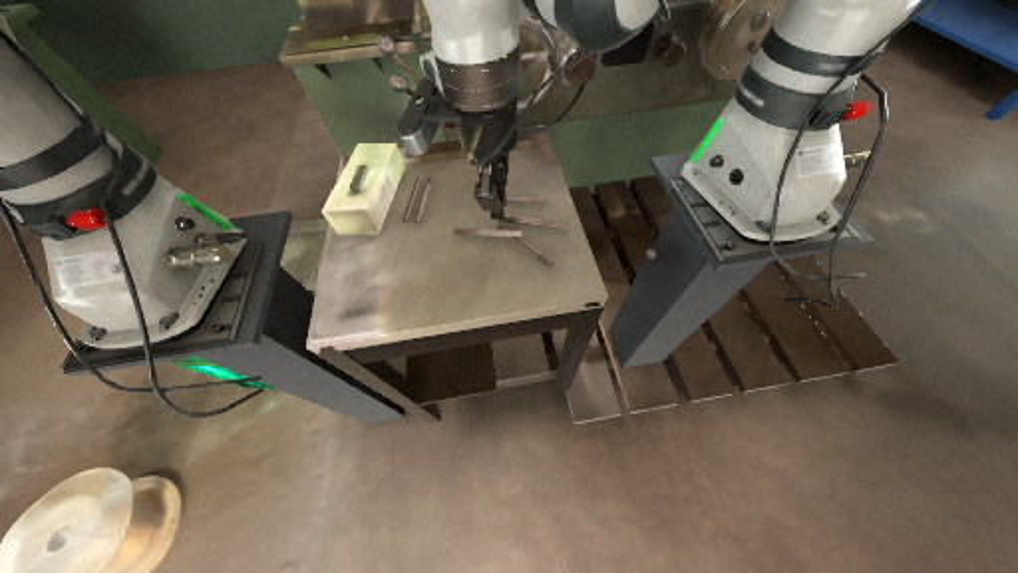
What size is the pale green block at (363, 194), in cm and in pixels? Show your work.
True span ≈ 20.5 cm
Endpoints: (344, 234), (389, 143)
Span in the image = √((389 - 344)² + (234 - 143)²) = 102 px
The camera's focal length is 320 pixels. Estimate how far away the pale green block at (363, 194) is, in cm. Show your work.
Distance from the camera = focal length × true span / span in the image = 320 × 20.5 / 102 = 64.3 cm
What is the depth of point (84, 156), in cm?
32.9
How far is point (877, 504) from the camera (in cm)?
92.6
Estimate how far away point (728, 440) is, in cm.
102.7
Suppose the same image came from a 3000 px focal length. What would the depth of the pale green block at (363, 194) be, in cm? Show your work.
Distance from the camera = focal length × true span / span in the image = 3000 × 20.5 / 102 = 602.9 cm
